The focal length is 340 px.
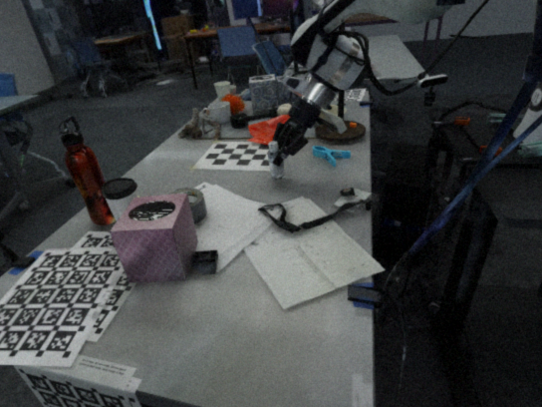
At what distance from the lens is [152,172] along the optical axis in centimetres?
106.5

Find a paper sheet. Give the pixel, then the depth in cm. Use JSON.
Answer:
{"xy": [342, 262], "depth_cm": 65.3}

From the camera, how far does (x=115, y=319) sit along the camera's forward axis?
58.1cm

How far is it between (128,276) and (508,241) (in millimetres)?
1845

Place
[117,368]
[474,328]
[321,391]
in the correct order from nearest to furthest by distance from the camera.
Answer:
[321,391] < [117,368] < [474,328]

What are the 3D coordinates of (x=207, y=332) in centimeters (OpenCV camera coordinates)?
(-10.3, 20.8, 54.7)

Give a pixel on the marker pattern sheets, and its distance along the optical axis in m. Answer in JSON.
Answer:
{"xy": [37, 320], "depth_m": 0.583}

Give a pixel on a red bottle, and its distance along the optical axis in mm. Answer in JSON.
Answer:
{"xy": [77, 163], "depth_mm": 733}

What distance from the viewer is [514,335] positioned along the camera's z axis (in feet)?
4.037

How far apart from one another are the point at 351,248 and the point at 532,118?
0.540 m

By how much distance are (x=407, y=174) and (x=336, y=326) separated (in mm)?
1174

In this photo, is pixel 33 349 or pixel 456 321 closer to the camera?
pixel 33 349

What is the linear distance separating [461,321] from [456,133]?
0.645 meters

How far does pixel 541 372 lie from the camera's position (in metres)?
1.119

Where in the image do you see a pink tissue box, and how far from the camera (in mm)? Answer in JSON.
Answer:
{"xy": [145, 254], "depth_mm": 609}

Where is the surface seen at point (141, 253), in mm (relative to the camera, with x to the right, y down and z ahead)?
(-236, 91, 608)

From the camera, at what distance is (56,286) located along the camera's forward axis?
2.137 ft

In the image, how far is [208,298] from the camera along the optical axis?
1.991ft

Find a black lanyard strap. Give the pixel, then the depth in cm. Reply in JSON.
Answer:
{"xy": [290, 225], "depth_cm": 75.6}

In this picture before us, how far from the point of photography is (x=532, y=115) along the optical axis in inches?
31.82

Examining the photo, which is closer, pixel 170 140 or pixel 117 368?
pixel 117 368

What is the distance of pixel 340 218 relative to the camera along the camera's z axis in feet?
2.558
